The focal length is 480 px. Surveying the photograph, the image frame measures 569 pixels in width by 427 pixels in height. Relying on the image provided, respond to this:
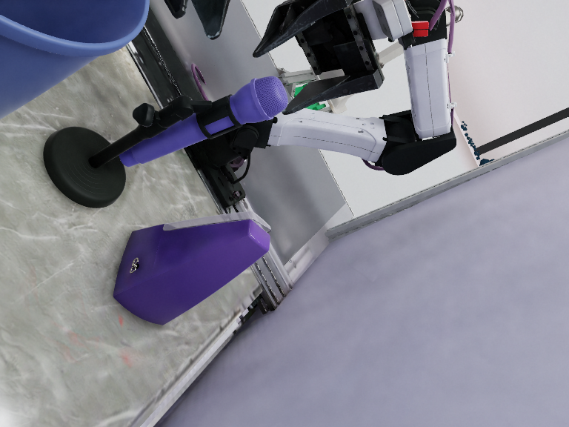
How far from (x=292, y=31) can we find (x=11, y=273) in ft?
1.33

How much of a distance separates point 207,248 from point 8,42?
29.2cm

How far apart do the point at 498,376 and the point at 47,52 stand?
0.41 meters

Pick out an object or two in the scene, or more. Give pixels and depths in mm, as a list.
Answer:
- purple box (181, 278): 563 mm
- black stand (80, 161): 605 mm
- purple microphone (248, 107): 540 mm

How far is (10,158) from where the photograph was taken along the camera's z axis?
1.802ft

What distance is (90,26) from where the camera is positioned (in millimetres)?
466

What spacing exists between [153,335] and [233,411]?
14.6cm

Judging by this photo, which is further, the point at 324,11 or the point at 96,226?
the point at 96,226

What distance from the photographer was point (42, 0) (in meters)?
0.49

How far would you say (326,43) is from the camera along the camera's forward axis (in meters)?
0.61

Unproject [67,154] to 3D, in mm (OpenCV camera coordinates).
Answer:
(-270, -73, 593)

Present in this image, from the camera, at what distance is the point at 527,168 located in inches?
32.80

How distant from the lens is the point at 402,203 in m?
1.04

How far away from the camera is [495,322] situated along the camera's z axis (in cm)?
43.7

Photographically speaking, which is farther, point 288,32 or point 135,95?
point 135,95

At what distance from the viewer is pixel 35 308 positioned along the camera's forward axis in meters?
0.51

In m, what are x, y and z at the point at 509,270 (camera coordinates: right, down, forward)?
(0.243, 0.061, 0.518)
